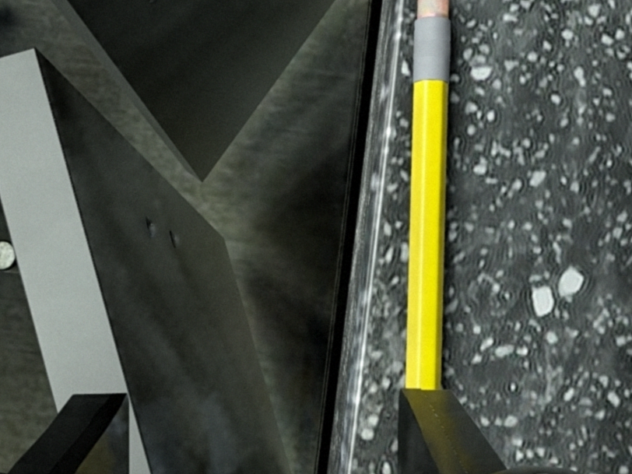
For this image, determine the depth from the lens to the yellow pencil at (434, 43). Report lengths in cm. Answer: approx. 19.5 cm
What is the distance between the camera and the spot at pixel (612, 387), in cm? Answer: approx. 19.9 cm
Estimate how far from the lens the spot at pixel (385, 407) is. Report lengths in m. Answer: approx. 0.197 m
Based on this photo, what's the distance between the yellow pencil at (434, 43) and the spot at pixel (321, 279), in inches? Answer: approx. 34.3 in
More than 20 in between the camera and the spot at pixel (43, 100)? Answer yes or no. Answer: no
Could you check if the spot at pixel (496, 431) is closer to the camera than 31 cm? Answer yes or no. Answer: yes
